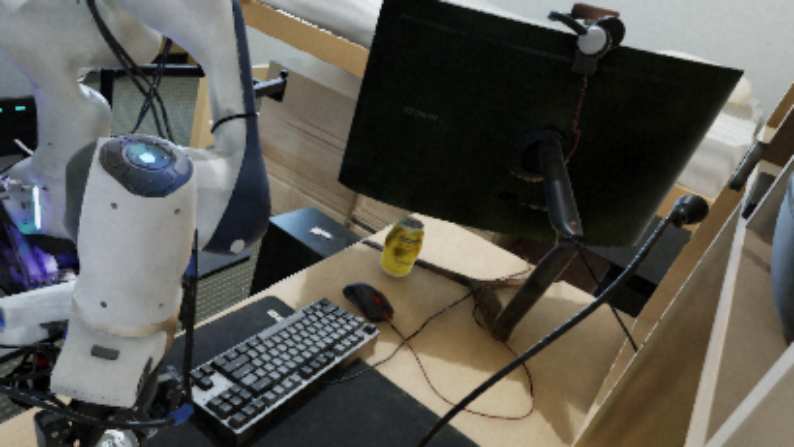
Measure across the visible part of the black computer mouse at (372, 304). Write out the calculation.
Physical span: about 10.3 cm
Opposite edges: (350, 282), (387, 319)
Span in pixels = sqrt((387 - 350)^2 + (319 - 282)^2) = 52 px
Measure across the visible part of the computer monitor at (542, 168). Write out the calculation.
Physical span: about 70.3 cm
Opposite edges: (362, 84), (652, 220)
Span in pixels = sqrt((652 - 362)^2 + (220 - 84)^2) = 320 px
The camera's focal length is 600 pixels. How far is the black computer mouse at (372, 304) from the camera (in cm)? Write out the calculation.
Depth = focal length * physical span / span in pixels = 600 * 10.3 / 52 = 118.8 cm
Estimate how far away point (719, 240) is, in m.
0.73
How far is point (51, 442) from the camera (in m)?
0.53
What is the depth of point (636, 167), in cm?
120.0
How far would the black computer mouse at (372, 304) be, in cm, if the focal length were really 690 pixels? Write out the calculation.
Depth = focal length * physical span / span in pixels = 690 * 10.3 / 52 = 136.7 cm
